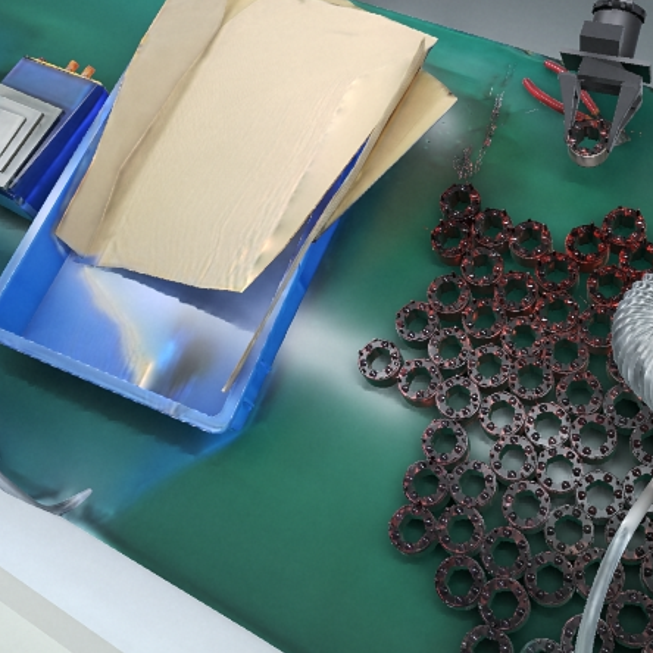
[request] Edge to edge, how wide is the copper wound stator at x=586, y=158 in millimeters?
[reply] 45
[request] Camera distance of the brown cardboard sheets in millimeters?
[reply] 1137
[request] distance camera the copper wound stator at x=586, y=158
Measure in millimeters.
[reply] 1037
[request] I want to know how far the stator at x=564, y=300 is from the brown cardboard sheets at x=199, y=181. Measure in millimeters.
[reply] 475
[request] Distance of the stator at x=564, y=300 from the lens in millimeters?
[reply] 1005
